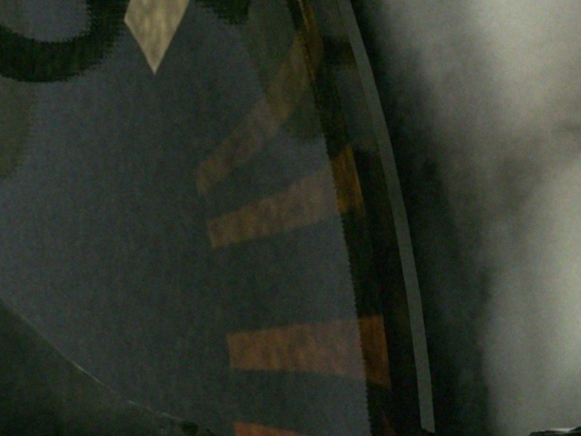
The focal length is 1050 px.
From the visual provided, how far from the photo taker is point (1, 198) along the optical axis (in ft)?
0.647

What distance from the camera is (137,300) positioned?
15.5cm

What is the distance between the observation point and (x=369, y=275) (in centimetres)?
10.1

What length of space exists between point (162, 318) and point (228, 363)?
1.8cm

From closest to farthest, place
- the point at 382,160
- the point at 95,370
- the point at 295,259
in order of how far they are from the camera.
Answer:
1. the point at 382,160
2. the point at 295,259
3. the point at 95,370

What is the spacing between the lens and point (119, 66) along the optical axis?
15.5 cm

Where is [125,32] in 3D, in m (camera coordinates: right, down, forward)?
(-0.024, -0.026, 0.152)

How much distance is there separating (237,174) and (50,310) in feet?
0.215

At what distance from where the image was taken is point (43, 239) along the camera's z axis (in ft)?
0.598

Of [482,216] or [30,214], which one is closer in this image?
[482,216]

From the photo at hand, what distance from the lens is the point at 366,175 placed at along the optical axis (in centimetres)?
9.8

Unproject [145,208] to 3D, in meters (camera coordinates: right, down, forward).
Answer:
(-0.021, -0.001, 0.151)

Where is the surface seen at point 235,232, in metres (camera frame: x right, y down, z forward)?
(-0.007, 0.002, 0.132)

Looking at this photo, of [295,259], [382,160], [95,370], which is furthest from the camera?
[95,370]

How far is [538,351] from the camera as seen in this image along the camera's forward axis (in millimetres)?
105

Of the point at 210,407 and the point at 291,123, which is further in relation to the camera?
the point at 210,407

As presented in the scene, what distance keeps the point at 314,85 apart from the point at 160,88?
42 mm

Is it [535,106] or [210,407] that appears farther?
[210,407]

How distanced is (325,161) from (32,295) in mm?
95

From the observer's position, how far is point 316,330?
118mm

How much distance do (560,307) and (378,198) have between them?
0.022 m

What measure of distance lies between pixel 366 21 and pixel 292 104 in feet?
0.050

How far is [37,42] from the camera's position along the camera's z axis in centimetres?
17.8
